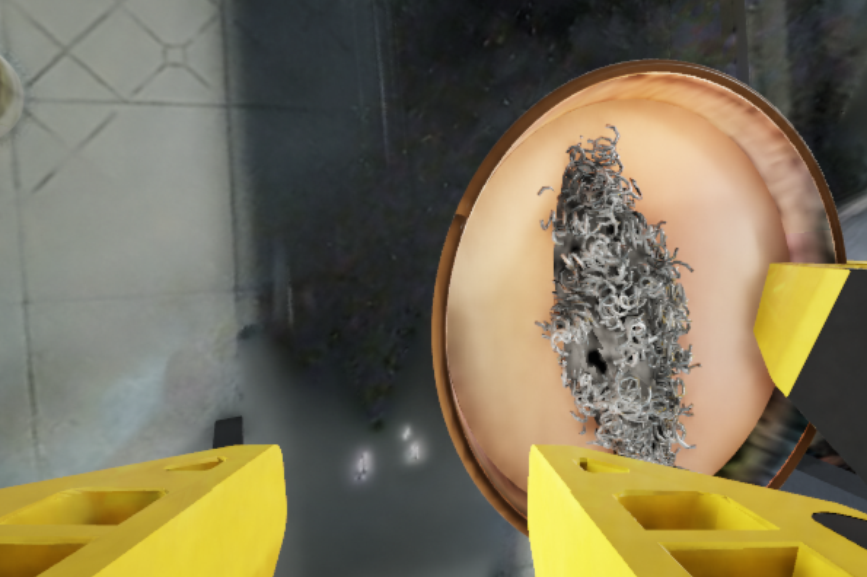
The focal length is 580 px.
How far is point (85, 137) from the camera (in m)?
0.868
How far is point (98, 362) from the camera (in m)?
0.891
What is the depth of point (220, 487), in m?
0.061
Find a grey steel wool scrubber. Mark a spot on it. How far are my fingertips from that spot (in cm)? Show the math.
Where the fingertips would meet: pixel (402, 478), depth ~ 8.2 cm
Grey steel wool scrubber: pixel (622, 347), depth ~ 13.6 cm
Forward = object depth - fingertip depth = 13.6 - 8.2 = 5.4 cm
Right of the fingertips ~ 4.8 cm
Down from the fingertips ~ -1.0 cm
Total distance = sqrt(forward**2 + right**2 + down**2) = sqrt(5.4**2 + 4.8**2 + (-1.0)**2) = 7.3 cm
